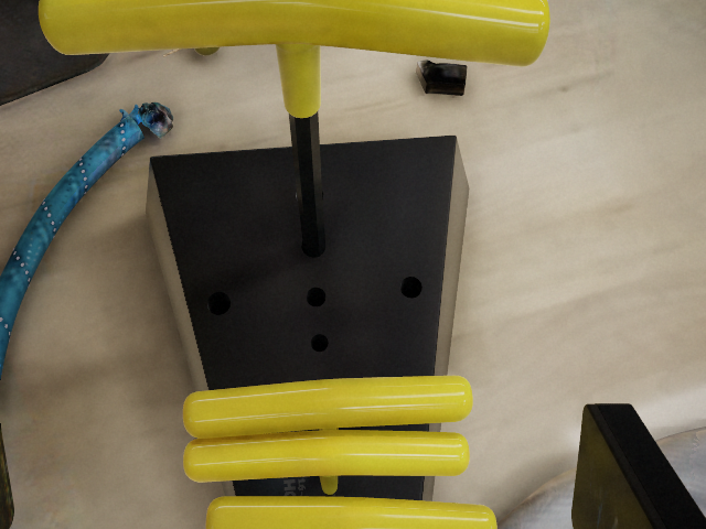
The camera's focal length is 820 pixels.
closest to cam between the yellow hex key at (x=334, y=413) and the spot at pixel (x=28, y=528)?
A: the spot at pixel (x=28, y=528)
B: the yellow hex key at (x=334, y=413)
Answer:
B
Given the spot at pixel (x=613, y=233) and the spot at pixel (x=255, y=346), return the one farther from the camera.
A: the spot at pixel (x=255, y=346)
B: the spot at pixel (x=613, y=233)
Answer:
B
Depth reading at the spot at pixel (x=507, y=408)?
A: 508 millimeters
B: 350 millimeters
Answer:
B
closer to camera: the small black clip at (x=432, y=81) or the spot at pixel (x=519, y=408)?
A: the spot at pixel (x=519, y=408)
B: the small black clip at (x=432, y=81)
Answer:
A
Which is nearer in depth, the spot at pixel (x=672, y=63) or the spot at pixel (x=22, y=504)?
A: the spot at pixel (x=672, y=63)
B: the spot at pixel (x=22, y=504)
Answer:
B
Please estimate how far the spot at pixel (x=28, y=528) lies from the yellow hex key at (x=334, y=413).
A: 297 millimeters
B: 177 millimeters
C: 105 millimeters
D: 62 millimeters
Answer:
B
